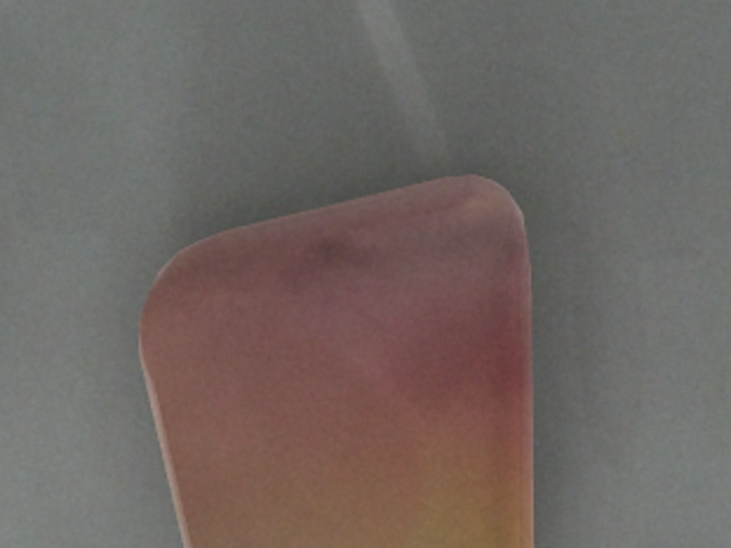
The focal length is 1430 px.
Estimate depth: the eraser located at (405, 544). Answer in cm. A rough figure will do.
About 17 centimetres.

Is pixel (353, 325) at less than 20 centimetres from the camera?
Yes.

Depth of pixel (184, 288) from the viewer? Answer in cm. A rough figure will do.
About 16 centimetres.

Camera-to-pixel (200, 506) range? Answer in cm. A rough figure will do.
About 17 centimetres.

